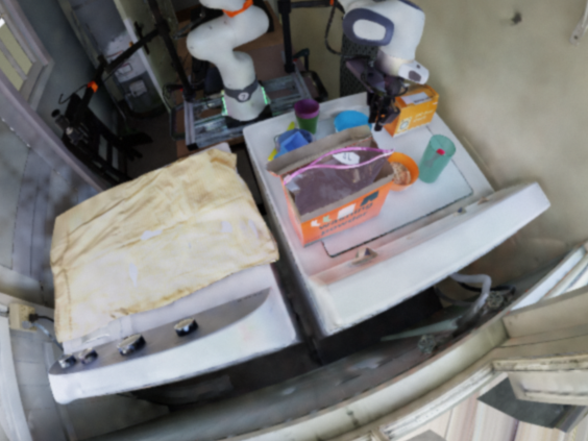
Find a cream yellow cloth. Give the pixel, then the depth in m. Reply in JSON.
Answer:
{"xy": [189, 182], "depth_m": 0.840}

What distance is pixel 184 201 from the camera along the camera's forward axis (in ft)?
2.652

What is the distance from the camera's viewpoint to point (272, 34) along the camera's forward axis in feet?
4.305

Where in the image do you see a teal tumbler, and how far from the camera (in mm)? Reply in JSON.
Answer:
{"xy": [432, 157], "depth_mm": 708}

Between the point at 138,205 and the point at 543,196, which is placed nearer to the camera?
the point at 543,196

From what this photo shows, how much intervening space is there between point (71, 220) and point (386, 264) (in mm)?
1024

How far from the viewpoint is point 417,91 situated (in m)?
0.808

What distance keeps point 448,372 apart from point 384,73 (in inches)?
25.42

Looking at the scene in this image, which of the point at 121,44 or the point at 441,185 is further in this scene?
the point at 121,44

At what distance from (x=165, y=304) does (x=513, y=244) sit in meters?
1.149

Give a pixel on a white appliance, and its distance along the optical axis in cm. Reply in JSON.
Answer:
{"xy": [447, 193], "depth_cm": 78.8}

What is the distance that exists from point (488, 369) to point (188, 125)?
3.859 ft

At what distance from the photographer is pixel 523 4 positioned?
1.394 ft

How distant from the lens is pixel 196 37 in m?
0.649

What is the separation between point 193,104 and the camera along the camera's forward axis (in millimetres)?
1073

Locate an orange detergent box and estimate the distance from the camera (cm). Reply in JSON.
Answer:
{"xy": [289, 163], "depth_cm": 68.4}

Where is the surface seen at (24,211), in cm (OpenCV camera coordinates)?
(-114.9, -4.6, 85.4)

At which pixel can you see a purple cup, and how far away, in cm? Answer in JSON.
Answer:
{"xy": [303, 107], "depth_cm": 86.5}

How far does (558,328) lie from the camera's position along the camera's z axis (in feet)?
1.032

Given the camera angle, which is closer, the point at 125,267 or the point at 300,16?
the point at 125,267

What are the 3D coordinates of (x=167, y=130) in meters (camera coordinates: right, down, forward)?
(-1.035, -0.733, 2.133)

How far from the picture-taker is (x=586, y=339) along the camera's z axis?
0.690ft
